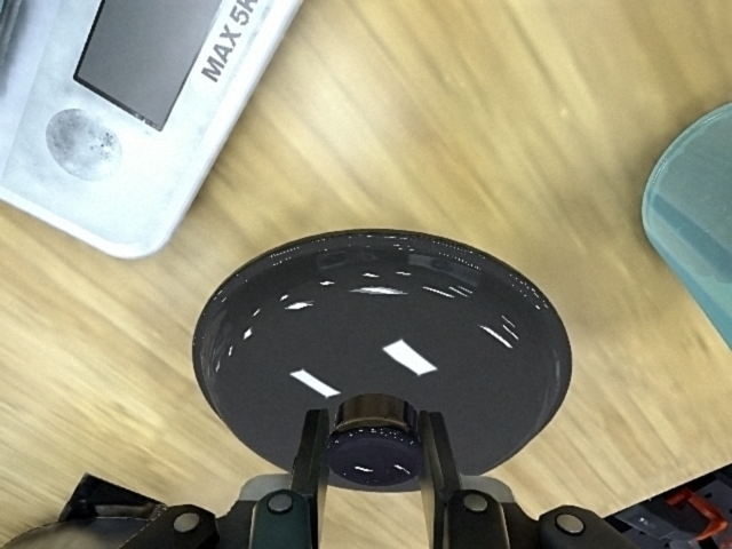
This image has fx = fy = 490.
> what depth is pixel (291, 140) at
a: 14.4 cm
b: 8.4 cm
a
> Which is at less depth: pixel (458, 21) or pixel (348, 526)?
a: pixel (348, 526)
b: pixel (458, 21)
b
> Now find how far pixel (291, 140) is from pixel (636, 50).
a: 6.6 cm
b: 4.4 cm
c: 9.8 cm
d: 14.5 cm
c
> Distance between pixel (152, 459) and pixel (726, 381) please
a: 13.5 cm
b: 23.8 cm
c: 7.7 cm
b
> Please report the distance between the lens and pixel (726, 381).
a: 55.1 cm
b: 19.5 cm
c: 32.8 cm
b
